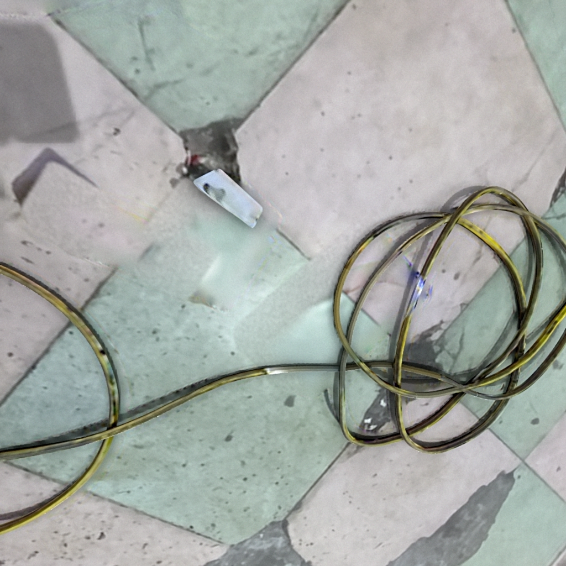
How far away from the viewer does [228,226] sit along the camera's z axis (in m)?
0.184

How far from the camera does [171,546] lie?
0.228m

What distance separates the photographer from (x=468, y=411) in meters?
0.288

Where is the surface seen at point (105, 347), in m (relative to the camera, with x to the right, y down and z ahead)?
(-0.149, 0.054, 0.180)

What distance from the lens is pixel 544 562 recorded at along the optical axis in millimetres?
405

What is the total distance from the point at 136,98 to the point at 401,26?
22.8 cm

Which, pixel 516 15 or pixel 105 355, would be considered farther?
pixel 516 15

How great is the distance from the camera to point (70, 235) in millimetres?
162

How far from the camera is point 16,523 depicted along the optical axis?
18.2cm

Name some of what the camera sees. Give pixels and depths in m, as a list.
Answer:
- yellow extension cord (529,312): 0.260 m
- small white slab (218,185): 0.160 m

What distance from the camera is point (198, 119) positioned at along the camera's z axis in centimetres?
16.5

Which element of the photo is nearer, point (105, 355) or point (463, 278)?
point (105, 355)

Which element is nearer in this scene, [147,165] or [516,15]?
[147,165]

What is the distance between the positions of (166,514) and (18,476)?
13.4 cm

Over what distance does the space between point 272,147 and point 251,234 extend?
74 mm

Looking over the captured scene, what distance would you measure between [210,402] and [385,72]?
1.119 ft

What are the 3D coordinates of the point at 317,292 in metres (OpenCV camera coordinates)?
(0.034, 0.009, 0.211)

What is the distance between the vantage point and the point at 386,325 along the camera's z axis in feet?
0.770
